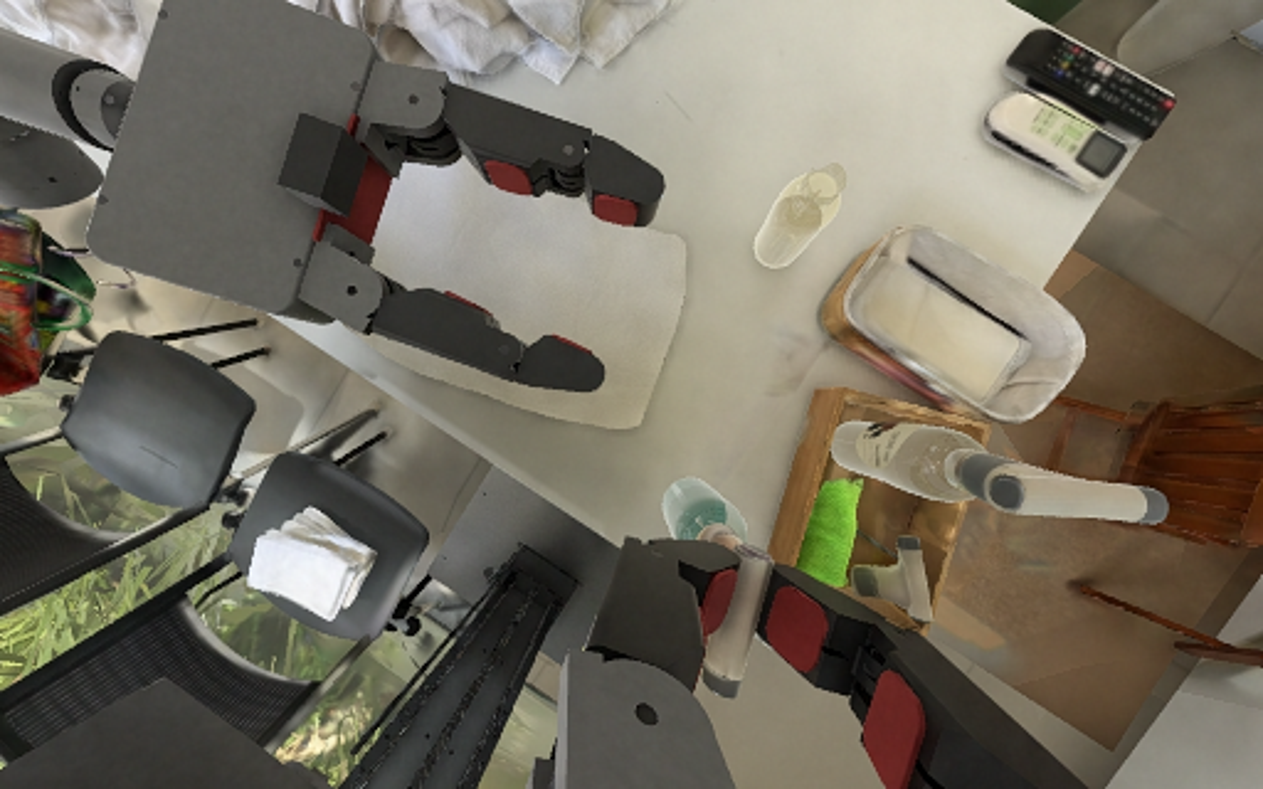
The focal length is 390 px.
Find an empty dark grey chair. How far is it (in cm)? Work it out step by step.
Position in the image: (168, 405)
Endpoints: (108, 333), (193, 517)
Apparent size = √((193 − 108)² + (517 − 333)²) = 203 px
Real size ≈ 54.0 cm
Distance from the camera = focal length × real size / apparent size = 390 × 54.0 / 203 = 103.7 cm
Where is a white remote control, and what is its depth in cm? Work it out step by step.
Position in the image: (1057, 154)
Endpoints: (988, 108), (1114, 171)
Apparent size = √((1114 − 988)² + (171 − 108)²) = 141 px
Real size ≈ 15.2 cm
Distance from the camera = focal length × real size / apparent size = 390 × 15.2 / 141 = 42.0 cm
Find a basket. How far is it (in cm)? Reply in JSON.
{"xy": [1037, 366], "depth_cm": 41.1}
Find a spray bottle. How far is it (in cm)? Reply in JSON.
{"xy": [689, 521], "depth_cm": 30.5}
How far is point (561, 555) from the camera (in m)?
0.964
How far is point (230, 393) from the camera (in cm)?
100.0
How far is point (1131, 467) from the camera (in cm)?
100.0
